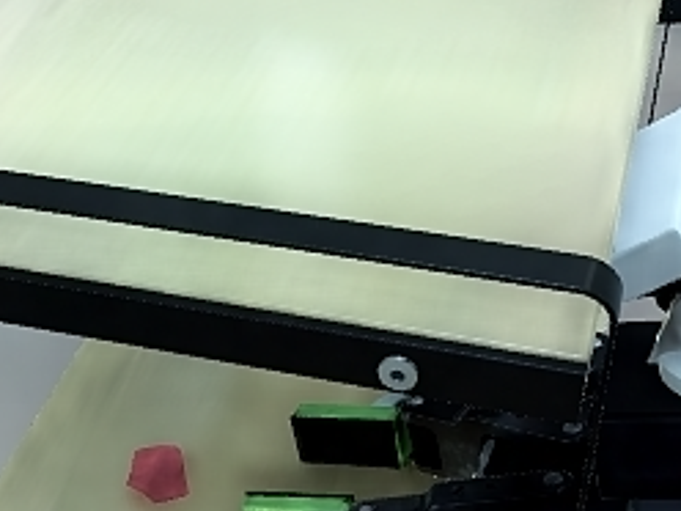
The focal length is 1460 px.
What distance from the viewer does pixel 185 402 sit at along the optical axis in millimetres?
549

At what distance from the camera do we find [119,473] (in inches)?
20.28

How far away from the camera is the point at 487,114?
0.37m

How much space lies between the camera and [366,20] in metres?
0.41

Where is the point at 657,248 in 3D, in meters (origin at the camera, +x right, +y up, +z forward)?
(0.075, 0.001, 0.360)

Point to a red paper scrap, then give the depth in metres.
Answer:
(157, 473), 0.512 metres

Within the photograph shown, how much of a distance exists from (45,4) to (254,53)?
0.07 m

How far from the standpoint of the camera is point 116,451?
52.5 centimetres

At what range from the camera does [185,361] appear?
1.867 ft

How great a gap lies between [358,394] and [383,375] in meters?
0.26

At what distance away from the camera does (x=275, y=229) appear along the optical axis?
28.7 cm

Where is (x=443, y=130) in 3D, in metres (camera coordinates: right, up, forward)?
(0.025, 0.030, 0.361)

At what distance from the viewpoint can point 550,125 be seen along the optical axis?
0.36 meters

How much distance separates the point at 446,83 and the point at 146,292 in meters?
0.11
